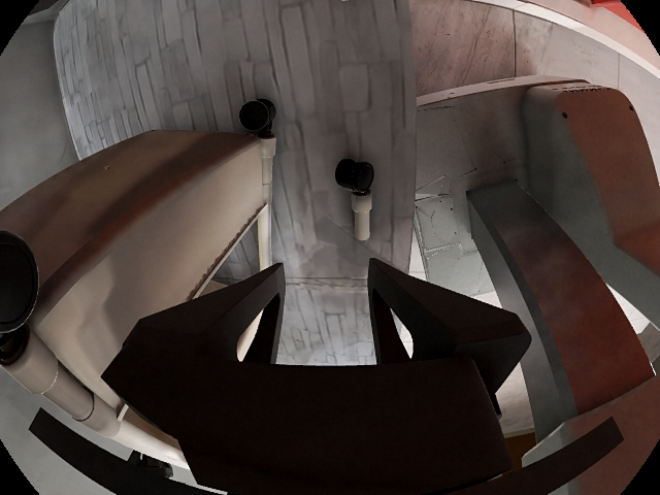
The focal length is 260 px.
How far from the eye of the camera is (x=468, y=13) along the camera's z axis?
1.341 ft

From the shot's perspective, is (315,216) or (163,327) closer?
(163,327)

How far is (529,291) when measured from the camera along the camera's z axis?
24.4 cm

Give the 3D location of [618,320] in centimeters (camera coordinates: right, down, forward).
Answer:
(30.3, 7.6, 14.7)

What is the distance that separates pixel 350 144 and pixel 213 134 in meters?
0.132

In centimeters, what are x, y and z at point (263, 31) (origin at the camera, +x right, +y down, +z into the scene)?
(-6.2, -20.0, 18.1)

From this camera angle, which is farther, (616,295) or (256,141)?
(616,295)

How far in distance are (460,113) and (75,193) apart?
0.526 meters

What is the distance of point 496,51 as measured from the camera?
17.68 inches

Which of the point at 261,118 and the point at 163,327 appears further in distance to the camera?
the point at 261,118

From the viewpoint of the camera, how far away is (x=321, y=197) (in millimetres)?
281

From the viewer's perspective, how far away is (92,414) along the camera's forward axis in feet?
0.210

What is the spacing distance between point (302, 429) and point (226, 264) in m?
0.370

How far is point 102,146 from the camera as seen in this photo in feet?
0.900

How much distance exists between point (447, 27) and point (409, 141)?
0.547m

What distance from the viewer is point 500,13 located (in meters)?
0.380

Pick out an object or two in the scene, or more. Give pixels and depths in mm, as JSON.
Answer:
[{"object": "caster", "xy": [358, 182], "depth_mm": 224}]

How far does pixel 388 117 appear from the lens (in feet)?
0.716
